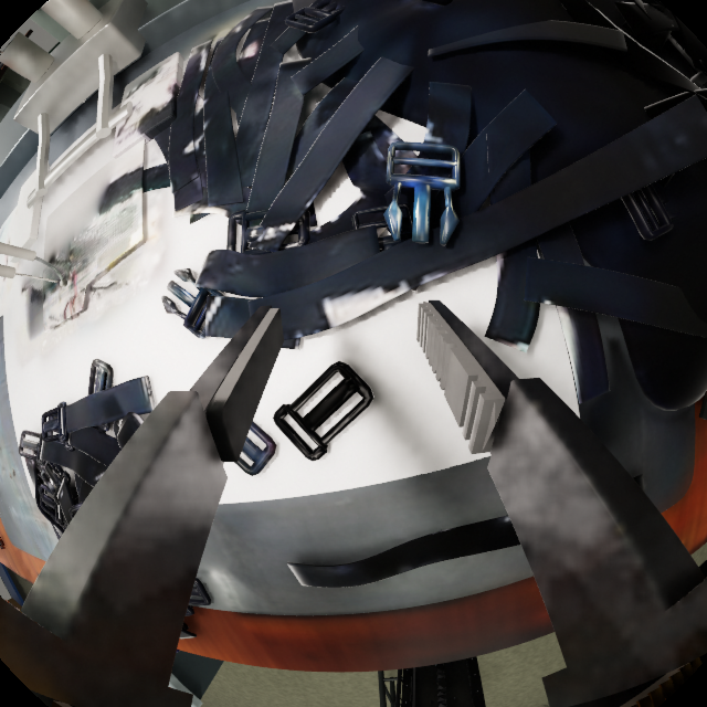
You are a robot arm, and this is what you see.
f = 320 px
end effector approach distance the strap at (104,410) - 1.3 inches
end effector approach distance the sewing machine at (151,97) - 5.2 inches
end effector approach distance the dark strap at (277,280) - 1.9 inches
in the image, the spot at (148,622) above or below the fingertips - below
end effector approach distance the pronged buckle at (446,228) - 1.2 inches
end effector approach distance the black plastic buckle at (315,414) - 0.8 inches
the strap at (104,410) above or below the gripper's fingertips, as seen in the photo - below
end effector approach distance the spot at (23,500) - 0.8 inches
